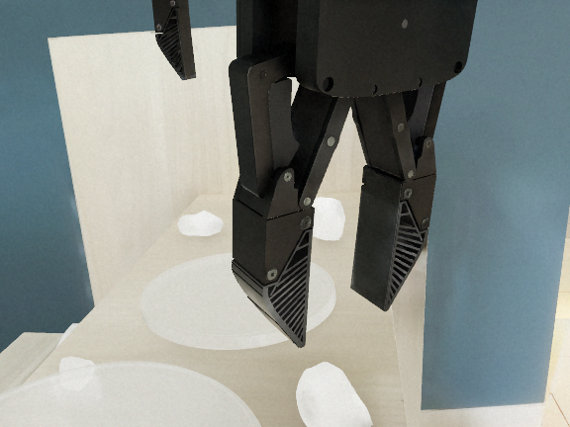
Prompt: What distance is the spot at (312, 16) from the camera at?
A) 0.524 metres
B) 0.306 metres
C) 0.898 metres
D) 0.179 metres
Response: D) 0.179 metres

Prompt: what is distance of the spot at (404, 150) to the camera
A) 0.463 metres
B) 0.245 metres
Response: B) 0.245 metres

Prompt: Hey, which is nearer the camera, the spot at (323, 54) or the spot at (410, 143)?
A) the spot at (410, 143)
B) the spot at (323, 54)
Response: B) the spot at (323, 54)

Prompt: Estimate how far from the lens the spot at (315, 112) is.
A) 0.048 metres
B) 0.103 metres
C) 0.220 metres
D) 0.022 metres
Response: C) 0.220 metres

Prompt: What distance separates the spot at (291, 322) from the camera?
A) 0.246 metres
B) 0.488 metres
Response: A) 0.246 metres

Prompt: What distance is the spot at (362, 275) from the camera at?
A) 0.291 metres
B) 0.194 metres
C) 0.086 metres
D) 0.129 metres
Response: A) 0.291 metres

